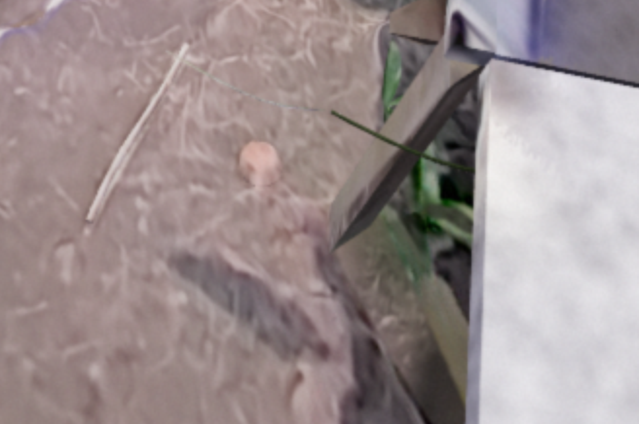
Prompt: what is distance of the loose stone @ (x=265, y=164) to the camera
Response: 1.2 m

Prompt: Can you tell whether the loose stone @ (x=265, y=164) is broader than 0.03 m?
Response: yes

